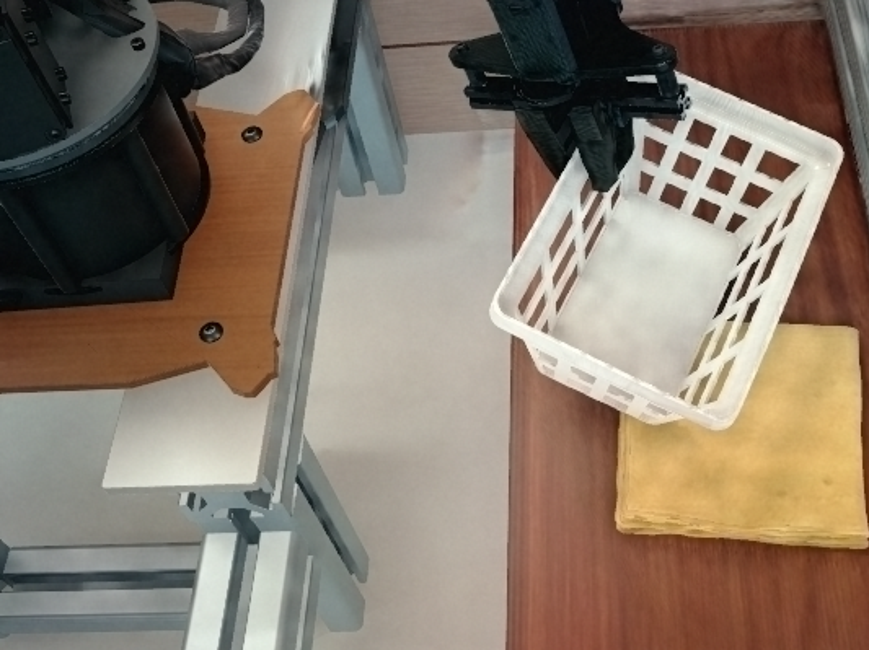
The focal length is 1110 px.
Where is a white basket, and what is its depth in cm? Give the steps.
Location: (621, 351)
Opposite edges: (596, 400), (729, 94)
Size in the image = √((729 − 596)² + (400 − 94)²) = 334 px
Physical size ≈ 14.6 cm
Distance = focal length × physical size / size in the image = 1110 × 14.6 / 334 = 48.5 cm
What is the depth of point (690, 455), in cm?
46.6
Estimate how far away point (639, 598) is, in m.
0.44
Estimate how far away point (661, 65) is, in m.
0.41
